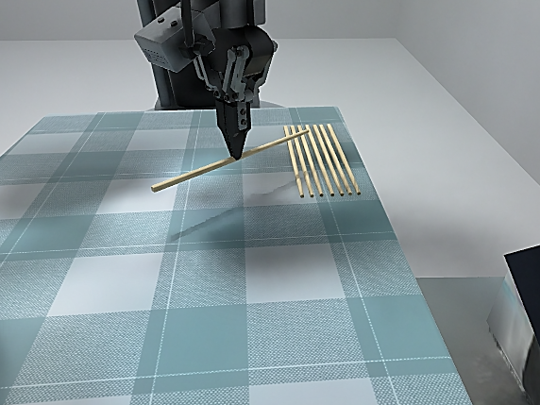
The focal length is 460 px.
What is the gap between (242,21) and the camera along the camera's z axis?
1.248ft

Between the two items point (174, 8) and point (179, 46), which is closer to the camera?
point (179, 46)

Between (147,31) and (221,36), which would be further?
(221,36)

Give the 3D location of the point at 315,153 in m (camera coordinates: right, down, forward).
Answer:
(0.058, -0.061, 0.580)

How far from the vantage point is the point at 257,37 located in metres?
0.383

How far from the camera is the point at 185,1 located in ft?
1.086

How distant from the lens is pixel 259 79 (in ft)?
1.362

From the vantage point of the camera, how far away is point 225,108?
437 millimetres

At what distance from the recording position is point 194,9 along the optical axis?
368 millimetres

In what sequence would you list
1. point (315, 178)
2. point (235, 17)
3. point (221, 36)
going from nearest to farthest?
point (235, 17) → point (221, 36) → point (315, 178)

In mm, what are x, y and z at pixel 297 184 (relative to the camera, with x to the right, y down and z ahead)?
(31, -20, 512)

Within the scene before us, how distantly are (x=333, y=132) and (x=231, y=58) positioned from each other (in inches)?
10.81

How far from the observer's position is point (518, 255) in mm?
732

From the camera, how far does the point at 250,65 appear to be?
0.391 meters

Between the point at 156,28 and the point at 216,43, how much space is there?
59 millimetres

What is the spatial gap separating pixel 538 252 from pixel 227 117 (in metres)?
0.554

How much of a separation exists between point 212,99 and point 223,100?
0.596 meters

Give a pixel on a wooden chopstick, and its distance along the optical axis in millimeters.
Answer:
[215, 166], 454 millimeters
